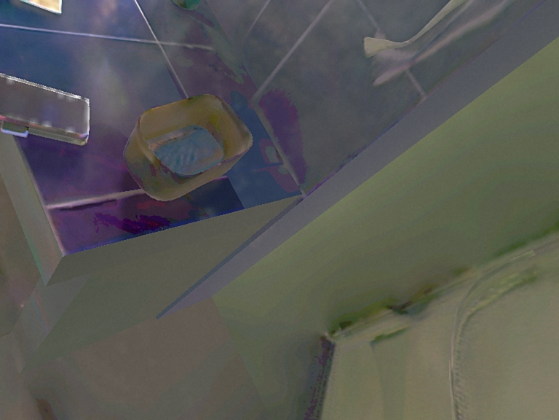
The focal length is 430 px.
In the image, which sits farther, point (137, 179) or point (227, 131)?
point (227, 131)

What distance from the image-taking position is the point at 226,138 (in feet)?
2.374

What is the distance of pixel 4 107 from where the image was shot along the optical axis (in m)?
0.530

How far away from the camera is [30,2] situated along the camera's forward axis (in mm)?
659

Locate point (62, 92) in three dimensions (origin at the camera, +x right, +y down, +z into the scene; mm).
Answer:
(-311, -167, 610)

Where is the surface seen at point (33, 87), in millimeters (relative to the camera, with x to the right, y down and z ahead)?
(-332, -165, 574)

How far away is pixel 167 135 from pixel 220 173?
99mm

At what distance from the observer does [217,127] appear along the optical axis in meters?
0.724

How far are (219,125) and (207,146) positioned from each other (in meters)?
0.053

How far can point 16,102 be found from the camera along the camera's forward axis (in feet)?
1.785

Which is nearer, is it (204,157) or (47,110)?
(47,110)

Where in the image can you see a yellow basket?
(145, 176)

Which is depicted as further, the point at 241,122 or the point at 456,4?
the point at 241,122

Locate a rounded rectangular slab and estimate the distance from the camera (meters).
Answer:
(20, 112), 0.538 meters

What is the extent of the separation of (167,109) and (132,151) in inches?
3.45

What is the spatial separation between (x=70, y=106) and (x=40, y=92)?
4.0cm

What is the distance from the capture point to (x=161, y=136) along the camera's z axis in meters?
0.641

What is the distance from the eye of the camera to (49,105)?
1.877ft

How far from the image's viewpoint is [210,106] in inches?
27.58
